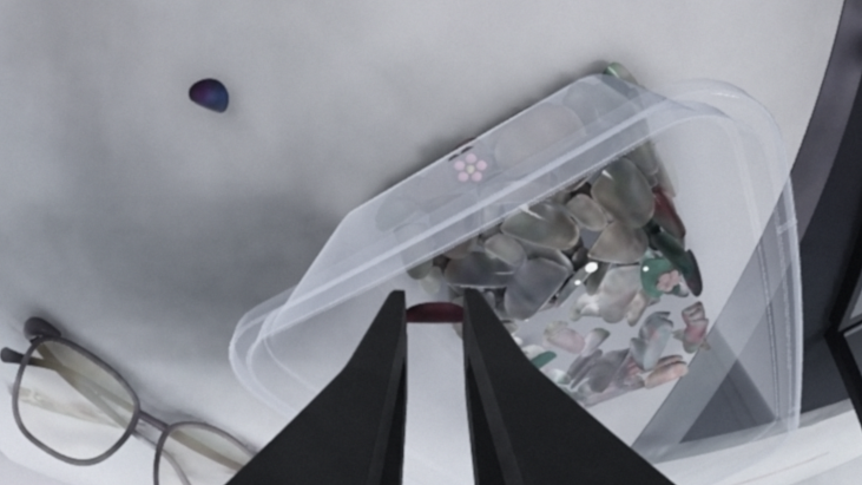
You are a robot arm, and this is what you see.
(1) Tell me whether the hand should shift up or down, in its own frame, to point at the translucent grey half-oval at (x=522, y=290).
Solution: down
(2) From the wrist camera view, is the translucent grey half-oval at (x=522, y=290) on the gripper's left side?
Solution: no
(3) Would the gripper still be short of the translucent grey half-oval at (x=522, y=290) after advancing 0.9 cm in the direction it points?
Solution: yes
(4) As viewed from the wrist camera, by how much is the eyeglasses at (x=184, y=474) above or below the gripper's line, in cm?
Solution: 12.9 down
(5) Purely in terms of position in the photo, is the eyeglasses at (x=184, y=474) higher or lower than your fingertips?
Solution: lower
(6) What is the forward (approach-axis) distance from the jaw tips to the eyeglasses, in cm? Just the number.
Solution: 0.5
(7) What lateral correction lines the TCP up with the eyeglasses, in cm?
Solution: 11.5 left
